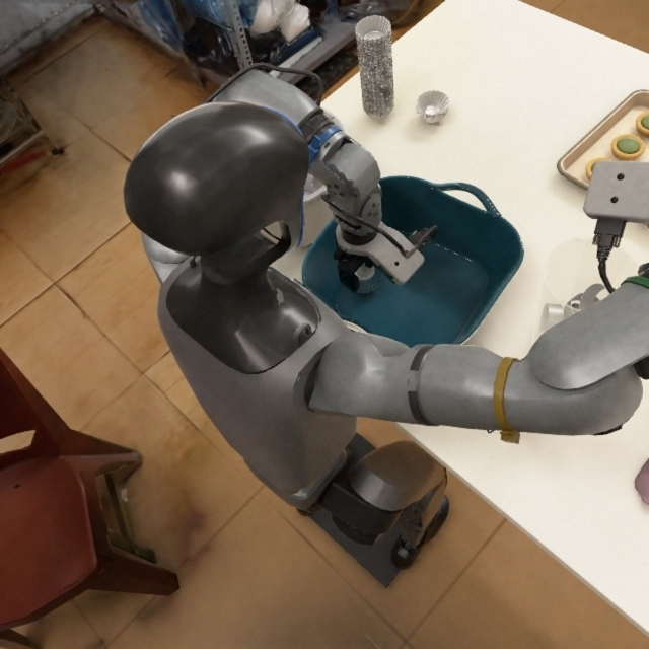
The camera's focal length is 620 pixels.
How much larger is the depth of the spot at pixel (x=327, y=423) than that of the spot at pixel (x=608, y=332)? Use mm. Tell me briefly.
216 mm.

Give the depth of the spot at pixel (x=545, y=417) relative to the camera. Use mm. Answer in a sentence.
The spot at pixel (x=545, y=417) sits about 424 mm away.

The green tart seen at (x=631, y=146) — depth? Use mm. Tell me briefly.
Depth: 949 mm.

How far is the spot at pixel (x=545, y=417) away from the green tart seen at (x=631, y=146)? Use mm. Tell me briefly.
Around 702 mm, point to point.

